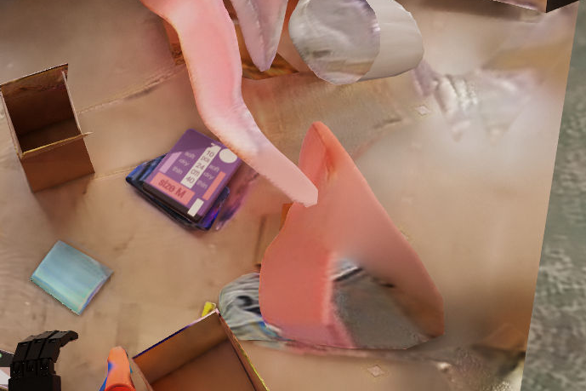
Query: the light blue packet at [80, 281] how wide
Result: 0.15 m
Query: Work out how far the tape dispenser at [121, 370] is from the camera's viewpoint.
Result: 4.26 m
